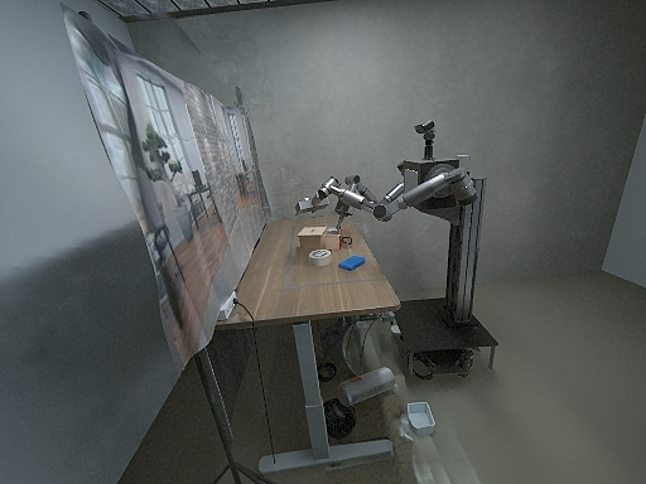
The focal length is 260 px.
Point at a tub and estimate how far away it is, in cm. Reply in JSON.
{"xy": [415, 416], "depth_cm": 146.3}
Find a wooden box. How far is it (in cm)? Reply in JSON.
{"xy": [312, 235], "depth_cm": 154.4}
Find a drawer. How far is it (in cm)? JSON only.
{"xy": [329, 242], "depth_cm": 156.2}
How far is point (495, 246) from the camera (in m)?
2.56
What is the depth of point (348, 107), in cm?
210.6
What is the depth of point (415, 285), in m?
2.67
